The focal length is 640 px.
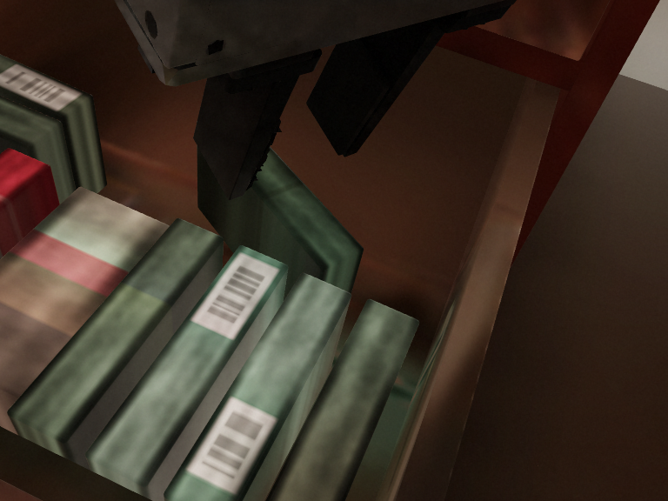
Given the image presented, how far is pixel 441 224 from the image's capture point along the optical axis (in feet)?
1.091

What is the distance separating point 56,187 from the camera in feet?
0.907

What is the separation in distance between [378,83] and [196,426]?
129 mm

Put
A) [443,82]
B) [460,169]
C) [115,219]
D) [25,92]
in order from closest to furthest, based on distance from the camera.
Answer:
[115,219], [25,92], [460,169], [443,82]

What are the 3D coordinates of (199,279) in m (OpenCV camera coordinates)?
(-0.048, 0.010, 0.228)

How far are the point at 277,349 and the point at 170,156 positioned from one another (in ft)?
0.545

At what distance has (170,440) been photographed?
18.2cm

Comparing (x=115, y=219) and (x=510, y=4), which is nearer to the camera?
(x=510, y=4)

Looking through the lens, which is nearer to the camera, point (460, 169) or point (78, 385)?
point (78, 385)

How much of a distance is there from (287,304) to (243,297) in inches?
0.60

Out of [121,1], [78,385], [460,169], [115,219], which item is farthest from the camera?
[460,169]

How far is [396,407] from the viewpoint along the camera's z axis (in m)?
0.260

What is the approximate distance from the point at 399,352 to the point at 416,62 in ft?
0.317

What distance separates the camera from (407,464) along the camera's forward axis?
0.570 ft

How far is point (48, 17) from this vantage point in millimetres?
384

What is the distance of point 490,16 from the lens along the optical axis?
20.1 cm

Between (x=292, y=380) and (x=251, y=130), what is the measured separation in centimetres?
7.9

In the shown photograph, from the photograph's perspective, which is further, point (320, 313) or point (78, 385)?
point (320, 313)

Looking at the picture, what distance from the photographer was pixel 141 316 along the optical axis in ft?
0.680

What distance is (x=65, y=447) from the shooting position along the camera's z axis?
181mm

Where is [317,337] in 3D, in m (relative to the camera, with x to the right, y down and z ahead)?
(-0.006, 0.029, 0.212)

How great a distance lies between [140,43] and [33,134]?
0.462 feet

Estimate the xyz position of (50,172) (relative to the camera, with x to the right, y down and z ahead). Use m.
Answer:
(-0.109, -0.030, 0.246)
